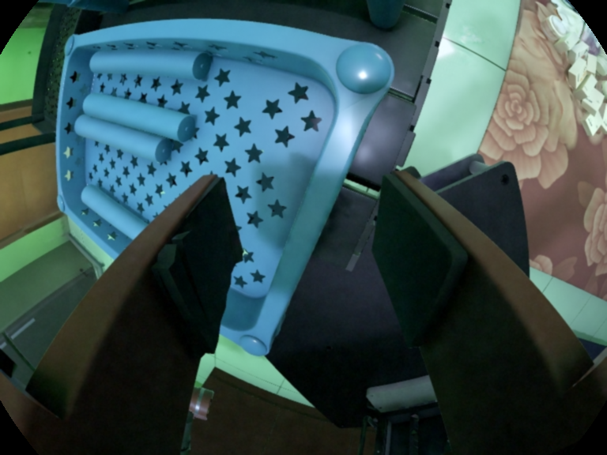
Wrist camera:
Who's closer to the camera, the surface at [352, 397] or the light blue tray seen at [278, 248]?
the light blue tray seen at [278, 248]
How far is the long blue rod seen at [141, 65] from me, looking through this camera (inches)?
4.2 inches
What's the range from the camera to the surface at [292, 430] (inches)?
37.7 inches
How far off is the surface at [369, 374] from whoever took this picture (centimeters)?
36.3 centimeters
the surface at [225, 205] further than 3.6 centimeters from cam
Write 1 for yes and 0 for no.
1
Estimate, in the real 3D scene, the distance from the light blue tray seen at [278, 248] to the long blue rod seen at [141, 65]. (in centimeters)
15.7 centimeters
